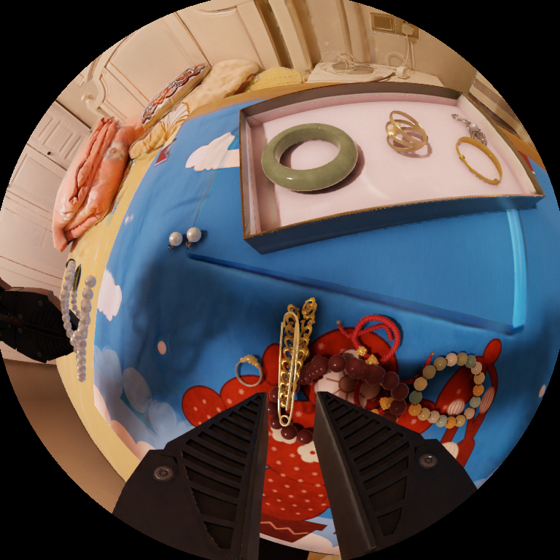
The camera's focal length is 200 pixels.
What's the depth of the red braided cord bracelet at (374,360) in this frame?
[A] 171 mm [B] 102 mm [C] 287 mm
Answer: B
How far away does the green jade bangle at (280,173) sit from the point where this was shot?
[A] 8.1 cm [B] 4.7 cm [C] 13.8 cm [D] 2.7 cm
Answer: C
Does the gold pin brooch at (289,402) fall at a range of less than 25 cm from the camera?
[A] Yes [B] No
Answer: A
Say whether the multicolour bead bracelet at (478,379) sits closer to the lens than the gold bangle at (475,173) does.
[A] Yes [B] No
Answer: A
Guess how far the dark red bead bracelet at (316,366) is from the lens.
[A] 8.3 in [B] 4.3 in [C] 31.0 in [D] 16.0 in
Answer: B
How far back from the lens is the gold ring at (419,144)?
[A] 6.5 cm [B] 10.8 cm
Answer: B
